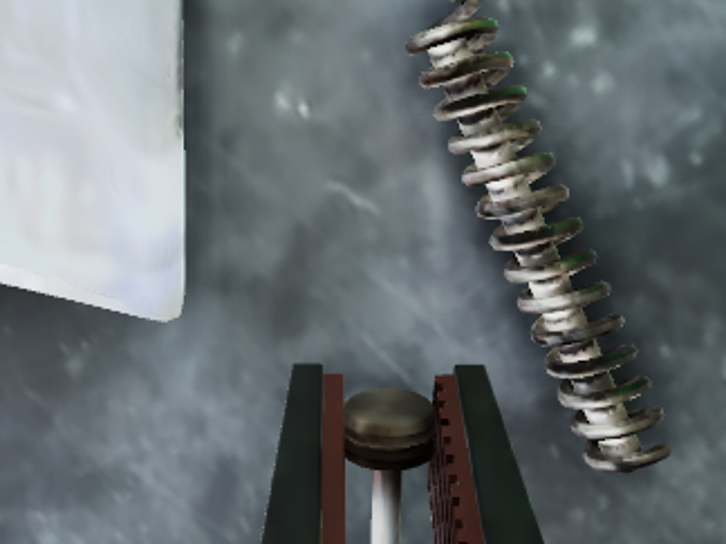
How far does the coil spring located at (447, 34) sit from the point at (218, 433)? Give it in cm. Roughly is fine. Around 9 cm, point to point.
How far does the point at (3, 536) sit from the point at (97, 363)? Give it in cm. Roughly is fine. Around 4 cm, point to point.
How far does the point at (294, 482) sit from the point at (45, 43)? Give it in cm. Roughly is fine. Around 10 cm, point to point.
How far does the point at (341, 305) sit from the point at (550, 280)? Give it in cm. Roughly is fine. Around 4 cm, point to point.
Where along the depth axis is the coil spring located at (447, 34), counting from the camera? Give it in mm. Looks like 183 mm.
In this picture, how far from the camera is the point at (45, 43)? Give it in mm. I'd say 185 mm.
